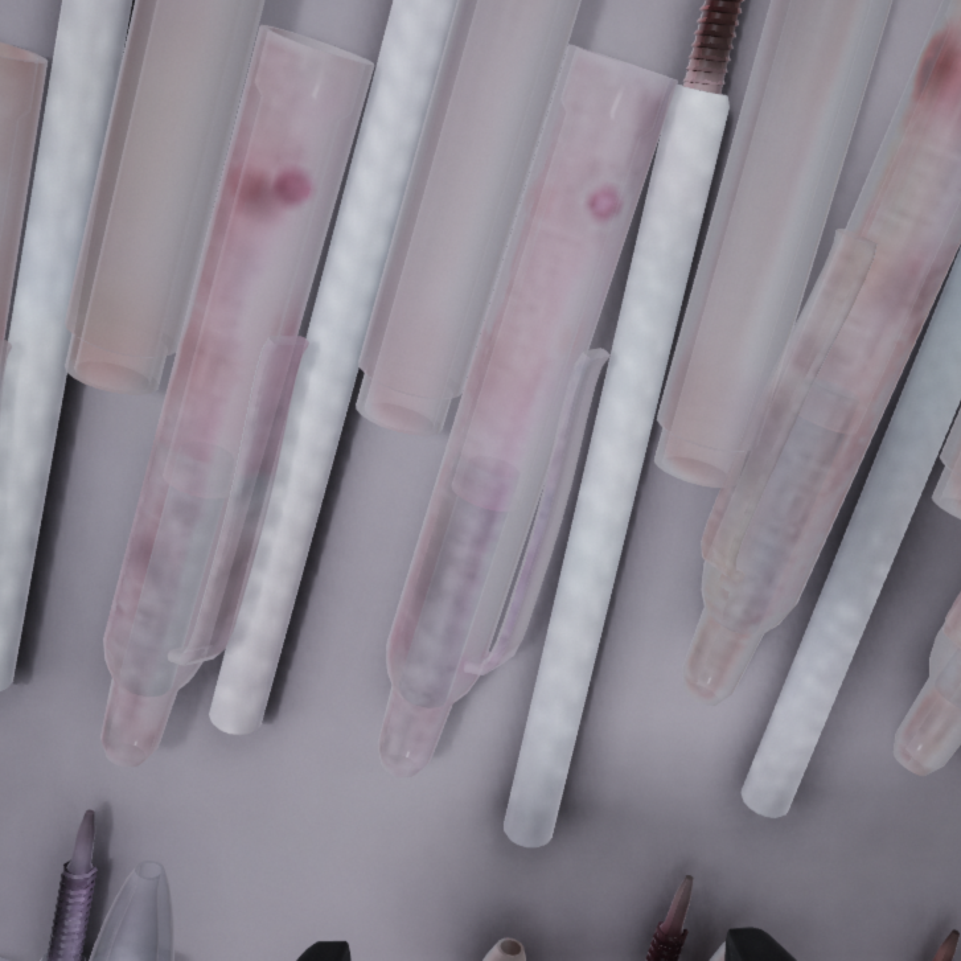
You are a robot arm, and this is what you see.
Question: how far is the pen barrel at (448, 313) in front of gripper along the direction its pointing
Round it.
Answer: 3 centimetres

Question: Break down the path from the hand to the pen refill at (567, 691) into its three gripper-frame parts. Round it.
Answer: right by 0 centimetres, up by 1 centimetre, forward by 4 centimetres

Question: Which side would I find the spot at (78, 230) on relative to my fingers, left or right?
Answer: left

Question: In a straight line, how far is the spot at (528, 904) from the fingertips? Round it.
Answer: 5 centimetres

Question: Along the gripper's pointing direction, how far is the fingertip plane from the spot at (78, 230)? Round it.
Answer: 4 centimetres

